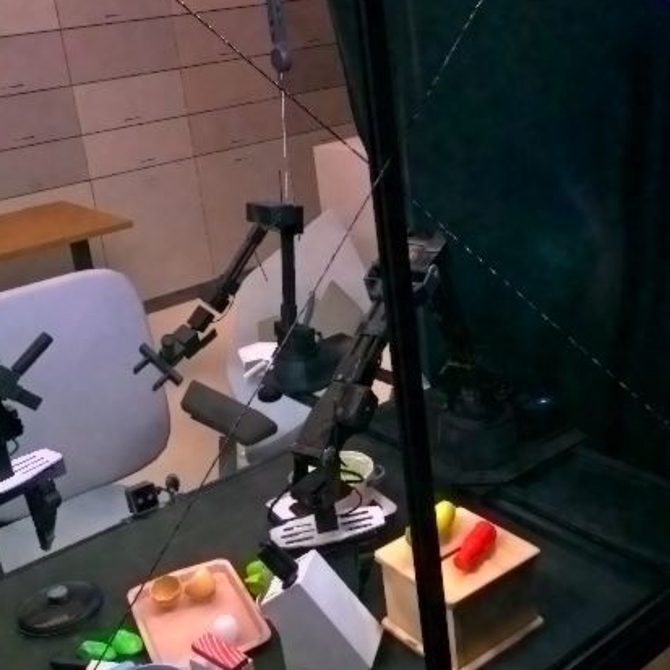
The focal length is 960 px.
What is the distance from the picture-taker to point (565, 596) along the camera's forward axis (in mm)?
1279

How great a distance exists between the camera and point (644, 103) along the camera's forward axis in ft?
4.208

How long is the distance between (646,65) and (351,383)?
22.98 inches

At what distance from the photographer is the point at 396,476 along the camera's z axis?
1630 mm

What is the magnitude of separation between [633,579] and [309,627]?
0.448 m

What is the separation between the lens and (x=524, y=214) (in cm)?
164.6

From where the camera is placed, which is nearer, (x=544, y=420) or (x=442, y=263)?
(x=442, y=263)

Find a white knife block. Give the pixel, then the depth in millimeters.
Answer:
[343, 651], 1166 millimeters

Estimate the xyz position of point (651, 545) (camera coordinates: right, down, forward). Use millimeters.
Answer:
(446, 296, 1358)

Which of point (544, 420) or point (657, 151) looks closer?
point (657, 151)

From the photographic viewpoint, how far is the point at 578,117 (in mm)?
1397

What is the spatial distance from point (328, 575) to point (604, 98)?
75.7 cm

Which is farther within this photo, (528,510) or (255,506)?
(255,506)

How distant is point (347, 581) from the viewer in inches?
54.02

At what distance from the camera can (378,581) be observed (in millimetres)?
1363

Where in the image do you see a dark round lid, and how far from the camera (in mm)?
(75, 604), 1377 mm

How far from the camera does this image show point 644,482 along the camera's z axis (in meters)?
1.500

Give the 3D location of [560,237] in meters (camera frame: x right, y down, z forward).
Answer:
(0.391, -0.169, 1.643)

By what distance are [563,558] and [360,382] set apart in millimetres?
392
